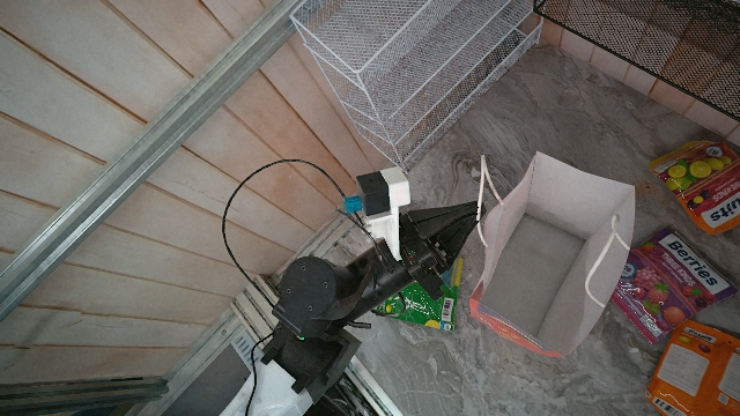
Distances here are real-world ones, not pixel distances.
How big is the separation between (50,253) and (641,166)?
86.6cm

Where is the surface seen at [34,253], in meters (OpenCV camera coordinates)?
(-0.365, 0.050, 0.449)

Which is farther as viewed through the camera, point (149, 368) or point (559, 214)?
point (149, 368)

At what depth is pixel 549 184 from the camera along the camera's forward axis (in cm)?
57.3

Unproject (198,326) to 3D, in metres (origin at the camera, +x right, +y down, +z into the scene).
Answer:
(-0.347, 0.240, 0.836)

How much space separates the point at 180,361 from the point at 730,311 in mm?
967

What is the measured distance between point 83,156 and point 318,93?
0.322 meters

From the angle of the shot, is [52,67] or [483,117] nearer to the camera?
[52,67]

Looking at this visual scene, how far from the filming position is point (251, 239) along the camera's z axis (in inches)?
30.28

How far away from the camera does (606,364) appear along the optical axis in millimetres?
636

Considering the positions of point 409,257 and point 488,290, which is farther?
point 488,290

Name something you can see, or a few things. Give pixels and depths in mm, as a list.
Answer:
- white wire basket rack (397, 34): 416 mm
- black wire basket (731, 9): 373 mm

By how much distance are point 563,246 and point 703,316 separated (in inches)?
8.38

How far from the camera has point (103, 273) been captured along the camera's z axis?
0.580 m

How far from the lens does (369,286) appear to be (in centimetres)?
43.6

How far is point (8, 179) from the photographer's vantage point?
1.374 ft

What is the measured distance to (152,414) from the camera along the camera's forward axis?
0.841 m

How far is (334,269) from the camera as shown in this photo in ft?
1.251
